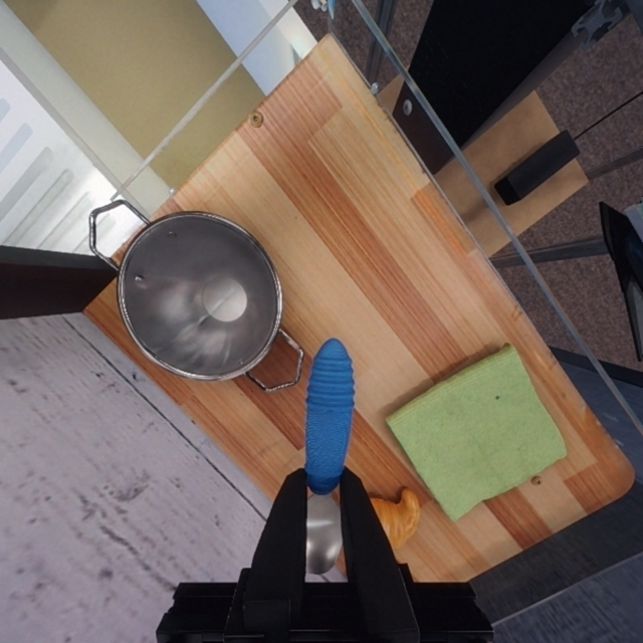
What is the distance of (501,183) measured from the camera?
16.53 inches

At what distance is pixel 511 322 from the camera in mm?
138

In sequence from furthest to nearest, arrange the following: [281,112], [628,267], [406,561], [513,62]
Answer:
[513,62] > [406,561] > [628,267] > [281,112]

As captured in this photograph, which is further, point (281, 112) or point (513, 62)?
point (513, 62)

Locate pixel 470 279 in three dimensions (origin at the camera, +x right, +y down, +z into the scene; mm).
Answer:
(101, -28, 134)

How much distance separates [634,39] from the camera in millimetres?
529

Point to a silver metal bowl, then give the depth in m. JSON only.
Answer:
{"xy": [180, 298], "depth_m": 0.137}

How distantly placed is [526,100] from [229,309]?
727 mm

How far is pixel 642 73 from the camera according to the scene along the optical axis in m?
0.54

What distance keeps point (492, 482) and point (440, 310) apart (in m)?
0.14

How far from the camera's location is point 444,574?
0.569 ft

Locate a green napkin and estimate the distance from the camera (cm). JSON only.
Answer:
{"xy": [481, 444], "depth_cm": 14.4}

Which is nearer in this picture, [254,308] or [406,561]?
[254,308]

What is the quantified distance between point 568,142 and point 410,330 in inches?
24.20

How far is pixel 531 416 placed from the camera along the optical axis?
0.461 ft

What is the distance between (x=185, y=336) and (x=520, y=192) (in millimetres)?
639

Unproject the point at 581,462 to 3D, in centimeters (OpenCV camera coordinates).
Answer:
(20.1, 10.9, 15.3)

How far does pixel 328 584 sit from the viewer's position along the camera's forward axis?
0.218ft

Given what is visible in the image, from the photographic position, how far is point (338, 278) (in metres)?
0.14
